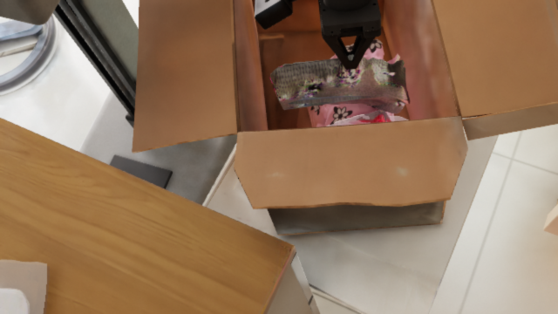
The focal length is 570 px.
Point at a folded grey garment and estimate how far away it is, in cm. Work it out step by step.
Pixel: (296, 81)
Endpoints: (271, 81), (406, 86)
Size in pixels = sqrt((406 - 271)^2 + (86 - 81)^2) = 135 px
Physical size: about 18.2 cm
Distance from the camera = focal length * physical size / size in pixels = 570 * 18.2 / 135 = 76.8 cm
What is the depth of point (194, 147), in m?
1.693
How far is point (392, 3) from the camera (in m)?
0.908
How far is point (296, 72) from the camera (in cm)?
76.2
